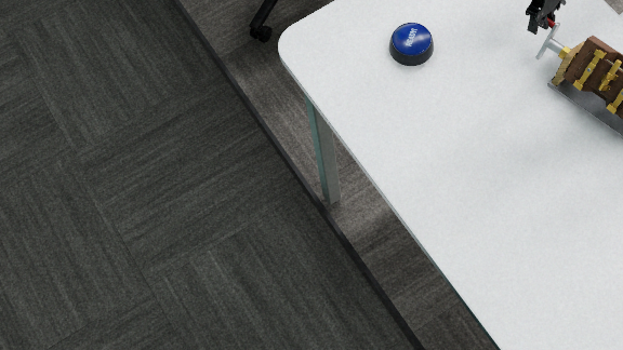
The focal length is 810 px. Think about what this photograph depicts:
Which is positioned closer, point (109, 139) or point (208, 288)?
point (208, 288)

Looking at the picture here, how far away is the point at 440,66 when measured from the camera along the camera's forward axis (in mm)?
1574

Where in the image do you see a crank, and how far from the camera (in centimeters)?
[551,42], 148.6 centimeters

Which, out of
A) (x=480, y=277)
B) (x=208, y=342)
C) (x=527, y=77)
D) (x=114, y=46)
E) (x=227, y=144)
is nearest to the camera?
(x=480, y=277)

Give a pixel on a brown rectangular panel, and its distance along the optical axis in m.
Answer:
(597, 67), 1.443 m

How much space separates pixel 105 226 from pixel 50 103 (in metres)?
0.465

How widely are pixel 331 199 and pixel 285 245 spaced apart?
0.181 meters

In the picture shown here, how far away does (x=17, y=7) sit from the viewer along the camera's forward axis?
8.785ft

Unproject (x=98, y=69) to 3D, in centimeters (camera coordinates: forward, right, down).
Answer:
(254.6, -66.0, -32.8)

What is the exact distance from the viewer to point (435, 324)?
83.39 inches

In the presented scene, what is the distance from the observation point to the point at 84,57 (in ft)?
8.431

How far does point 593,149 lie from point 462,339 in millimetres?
791

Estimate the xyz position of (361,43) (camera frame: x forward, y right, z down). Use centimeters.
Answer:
(161.2, 10.0, -26.1)

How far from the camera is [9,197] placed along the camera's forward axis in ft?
7.825

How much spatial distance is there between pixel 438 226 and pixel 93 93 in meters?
1.438

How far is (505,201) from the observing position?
4.740 feet

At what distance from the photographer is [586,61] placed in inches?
57.14

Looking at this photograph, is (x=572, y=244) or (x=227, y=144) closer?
(x=572, y=244)

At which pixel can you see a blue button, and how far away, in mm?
(410, 46), 1556 mm

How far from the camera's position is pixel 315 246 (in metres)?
2.238
